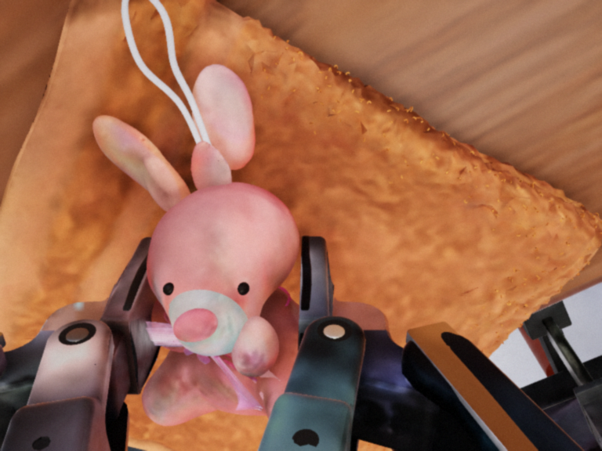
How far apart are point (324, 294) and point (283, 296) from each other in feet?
0.069

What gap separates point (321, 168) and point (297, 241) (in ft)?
0.108

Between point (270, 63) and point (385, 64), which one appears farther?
point (385, 64)

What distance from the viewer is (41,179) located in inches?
5.48

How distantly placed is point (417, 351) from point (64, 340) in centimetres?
6.6

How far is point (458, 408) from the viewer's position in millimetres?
89

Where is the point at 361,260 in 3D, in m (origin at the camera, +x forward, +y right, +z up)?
(0.171, 0.019, -0.011)

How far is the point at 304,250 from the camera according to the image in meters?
0.135

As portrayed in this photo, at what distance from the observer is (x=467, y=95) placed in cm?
16.7

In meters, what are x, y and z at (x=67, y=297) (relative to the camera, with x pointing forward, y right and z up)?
(0.164, -0.071, -0.022)

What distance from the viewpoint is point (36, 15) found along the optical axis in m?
0.156

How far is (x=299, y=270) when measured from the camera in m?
0.174

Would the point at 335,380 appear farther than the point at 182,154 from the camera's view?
No

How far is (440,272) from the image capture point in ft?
0.563

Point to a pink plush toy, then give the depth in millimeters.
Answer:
(197, 253), 116 millimeters

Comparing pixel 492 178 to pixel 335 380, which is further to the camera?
pixel 492 178

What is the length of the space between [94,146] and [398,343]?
11.5 cm

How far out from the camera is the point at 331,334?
0.102 m
